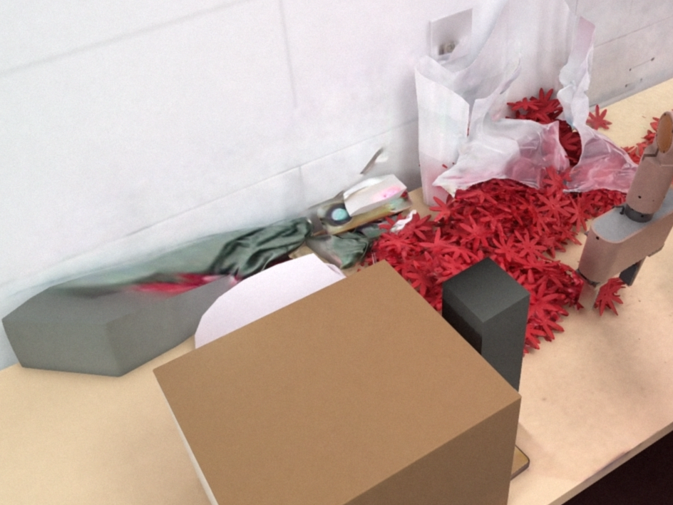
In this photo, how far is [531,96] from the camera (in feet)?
4.41

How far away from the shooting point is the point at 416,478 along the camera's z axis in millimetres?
677

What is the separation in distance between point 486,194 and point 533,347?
281 mm

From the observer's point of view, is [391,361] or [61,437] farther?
[61,437]

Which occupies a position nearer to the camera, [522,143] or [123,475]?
[123,475]

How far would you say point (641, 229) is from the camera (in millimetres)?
909

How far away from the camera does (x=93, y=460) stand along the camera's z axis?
0.95m

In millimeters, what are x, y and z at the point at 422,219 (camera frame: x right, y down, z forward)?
(148, -57, 1224)

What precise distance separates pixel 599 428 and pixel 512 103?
0.65 metres

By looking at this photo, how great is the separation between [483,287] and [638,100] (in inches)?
35.85

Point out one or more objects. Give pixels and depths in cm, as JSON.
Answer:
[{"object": "large translucent plastic bag", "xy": [519, 38], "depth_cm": 125.2}, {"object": "small green cloth", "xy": [346, 256], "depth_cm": 117.9}, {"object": "brown carton", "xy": [269, 445], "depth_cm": 68.2}]

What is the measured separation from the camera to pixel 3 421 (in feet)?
3.33

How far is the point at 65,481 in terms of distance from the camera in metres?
0.93

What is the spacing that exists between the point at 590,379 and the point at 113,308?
0.67 metres

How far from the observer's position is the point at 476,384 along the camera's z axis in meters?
0.71

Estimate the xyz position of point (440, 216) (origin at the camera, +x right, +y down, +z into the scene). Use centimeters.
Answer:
(17.2, -6.0, 118.2)

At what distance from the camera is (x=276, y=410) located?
71.2cm
